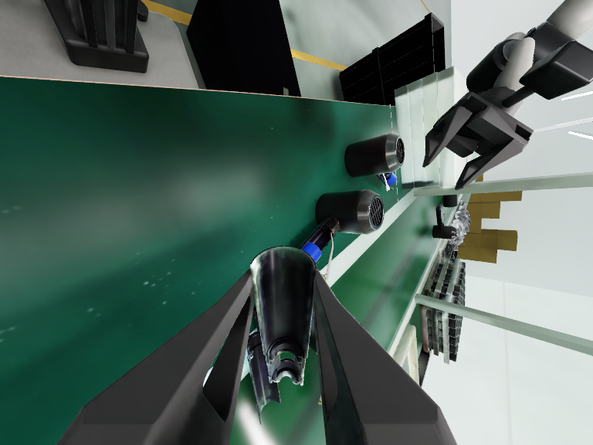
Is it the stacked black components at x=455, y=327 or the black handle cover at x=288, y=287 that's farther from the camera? the stacked black components
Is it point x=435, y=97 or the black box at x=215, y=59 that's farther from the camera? the black box at x=215, y=59
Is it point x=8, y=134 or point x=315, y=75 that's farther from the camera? point x=315, y=75
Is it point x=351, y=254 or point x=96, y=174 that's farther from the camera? point x=351, y=254
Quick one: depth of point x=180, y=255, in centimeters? 19.4 centimetres
